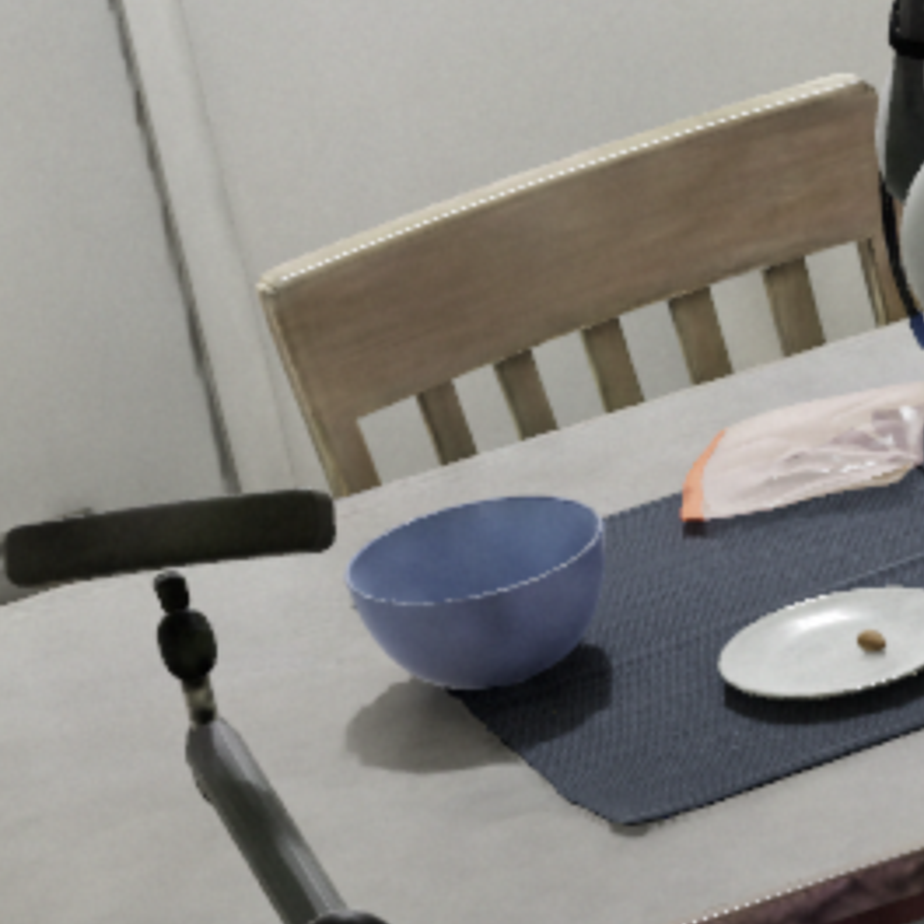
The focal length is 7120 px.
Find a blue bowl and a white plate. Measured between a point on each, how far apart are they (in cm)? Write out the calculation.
Blue bowl: at (474, 593), depth ≈ 410.8 cm
White plate: at (820, 645), depth ≈ 397.2 cm
Gap across the image ≈ 19.1 cm
Depth gap = 410.8 − 397.2 = 13.6 cm
Distance = √(gap across the image² + depth gap²) = √(19.1² + 13.6²) = 23.4 cm
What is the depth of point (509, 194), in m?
4.457
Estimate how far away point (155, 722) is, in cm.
410.9
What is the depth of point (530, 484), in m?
4.329
